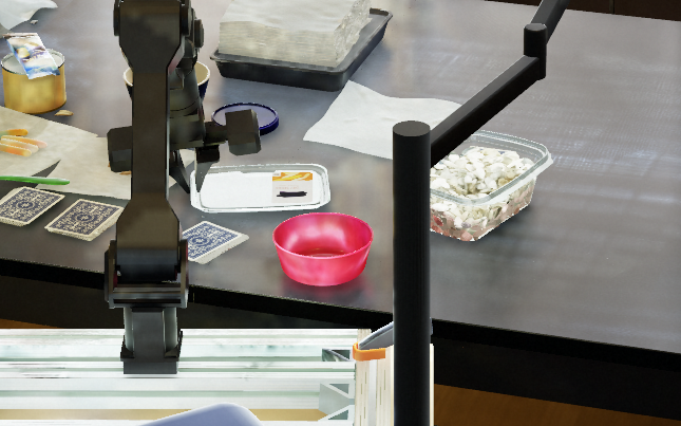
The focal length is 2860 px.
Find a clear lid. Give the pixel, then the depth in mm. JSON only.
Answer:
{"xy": [223, 197], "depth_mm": 3555}

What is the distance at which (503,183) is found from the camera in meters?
3.50

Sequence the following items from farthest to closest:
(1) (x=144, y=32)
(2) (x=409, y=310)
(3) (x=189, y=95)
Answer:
(3) (x=189, y=95), (1) (x=144, y=32), (2) (x=409, y=310)

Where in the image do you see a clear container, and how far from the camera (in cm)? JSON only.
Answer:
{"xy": [467, 210], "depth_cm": 341.6}

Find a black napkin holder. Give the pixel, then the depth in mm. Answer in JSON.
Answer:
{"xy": [307, 74], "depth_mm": 3845}

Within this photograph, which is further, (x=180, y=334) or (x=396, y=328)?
(x=180, y=334)

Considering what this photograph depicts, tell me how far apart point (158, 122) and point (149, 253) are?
148mm

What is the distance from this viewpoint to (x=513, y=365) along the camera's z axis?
329.5 cm

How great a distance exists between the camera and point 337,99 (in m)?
3.81

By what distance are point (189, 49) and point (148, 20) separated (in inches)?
10.13

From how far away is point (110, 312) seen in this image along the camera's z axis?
3.44 m

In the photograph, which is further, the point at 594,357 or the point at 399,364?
the point at 594,357

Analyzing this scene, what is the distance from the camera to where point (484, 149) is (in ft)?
11.69

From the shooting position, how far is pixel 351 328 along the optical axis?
3.34 meters

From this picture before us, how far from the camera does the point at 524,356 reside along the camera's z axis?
328.5 centimetres

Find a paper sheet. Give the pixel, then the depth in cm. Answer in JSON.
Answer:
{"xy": [64, 137], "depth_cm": 372.5}

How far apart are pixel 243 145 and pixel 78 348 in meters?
0.43

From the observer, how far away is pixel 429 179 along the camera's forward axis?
2.62 meters

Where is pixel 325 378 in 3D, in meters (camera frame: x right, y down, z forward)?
(-0.016, 0.180, 3.101)

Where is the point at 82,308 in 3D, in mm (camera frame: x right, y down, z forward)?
(-311, 115, 3451)

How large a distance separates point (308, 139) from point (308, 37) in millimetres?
192
